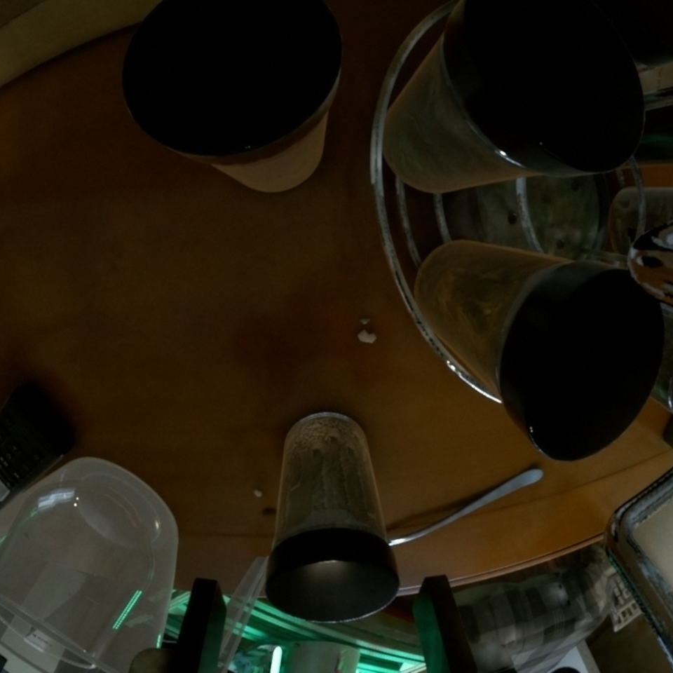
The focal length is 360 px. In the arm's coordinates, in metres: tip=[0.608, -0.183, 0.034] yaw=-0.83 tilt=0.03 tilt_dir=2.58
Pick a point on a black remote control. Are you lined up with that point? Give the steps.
Black remote control: pixel (34, 434)
Spot straight below the gripper: (320, 560)
Offset right in the picture ≈ -0.164 m
Offset up in the picture ≈ 0.003 m
Picture right, in the arm's axes = (cos(yaw), sin(yaw)) = (cos(-0.83), sin(-0.83)) = (0.675, -0.738)
Picture up, in the arm's axes = (-sin(yaw), cos(yaw)) = (0.738, 0.675)
Move = offset right × picture right + offset up × picture up = -0.164 × (0.675, -0.738) + 0.003 × (0.738, 0.675) = (-0.108, 0.123) m
Goal = tip + move = (0.608, -0.183) + (-0.108, 0.123) = (0.500, -0.060) m
Length of the move = √((-0.108)² + 0.123²) = 0.164 m
Lined up (within 0.02 m)? 0.164 ≥ 0.02, so no
